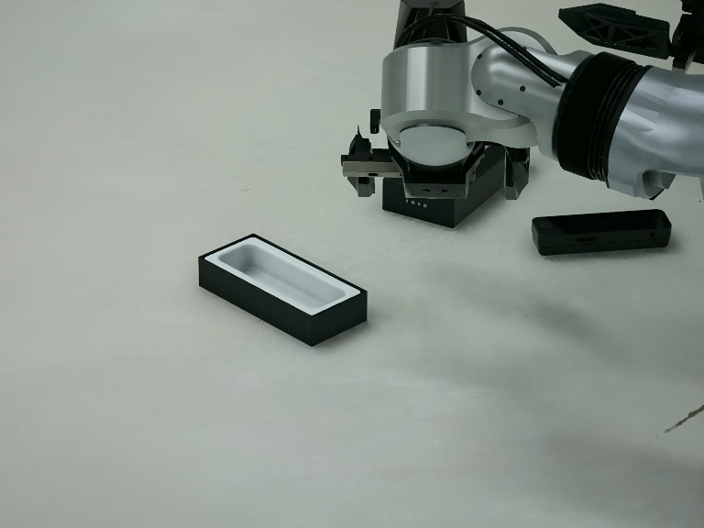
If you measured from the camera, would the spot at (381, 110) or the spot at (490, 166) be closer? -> the spot at (381, 110)
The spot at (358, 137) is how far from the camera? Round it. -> approximately 5 feet
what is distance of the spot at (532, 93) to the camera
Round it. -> approximately 4 feet
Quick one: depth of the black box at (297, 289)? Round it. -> approximately 5 feet
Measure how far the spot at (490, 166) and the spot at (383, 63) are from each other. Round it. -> approximately 1 foot
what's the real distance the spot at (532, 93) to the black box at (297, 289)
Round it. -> approximately 1 foot
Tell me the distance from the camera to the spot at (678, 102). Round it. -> approximately 4 feet
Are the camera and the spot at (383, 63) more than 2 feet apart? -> yes
